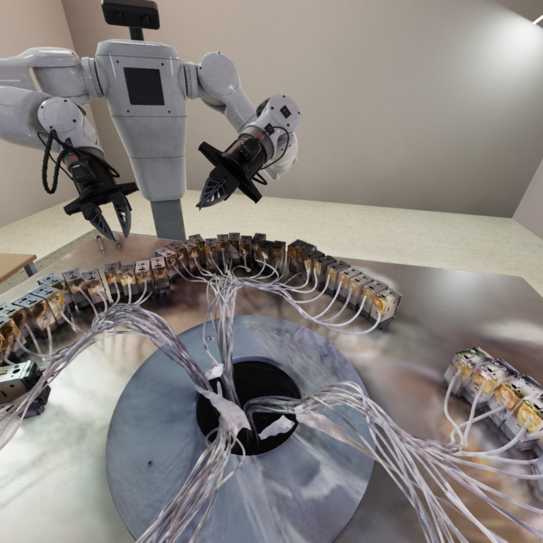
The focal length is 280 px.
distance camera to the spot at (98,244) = 69.8 centimeters.
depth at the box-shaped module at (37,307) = 40.2 centimeters.
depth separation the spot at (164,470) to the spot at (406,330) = 19.3 centimeters.
